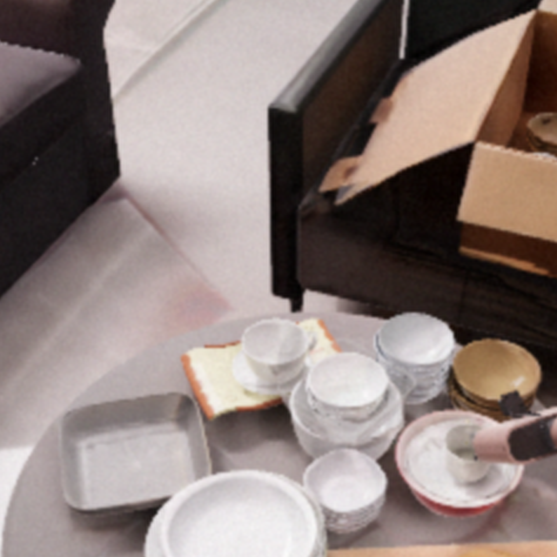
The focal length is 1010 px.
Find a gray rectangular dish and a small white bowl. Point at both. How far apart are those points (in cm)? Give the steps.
Gray rectangular dish: pixel (158, 428), depth ≈ 148.3 cm
Small white bowl: pixel (353, 388), depth ≈ 144.6 cm
Difference across the image ≈ 29.5 cm
Depth difference = 148.3 - 144.6 = 3.7 cm
Distance = √(difference across the image² + depth difference²) = √(29.5² + 3.7²) = 29.7 cm
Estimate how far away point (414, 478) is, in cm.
137.3
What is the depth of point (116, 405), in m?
1.474
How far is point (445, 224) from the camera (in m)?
1.975
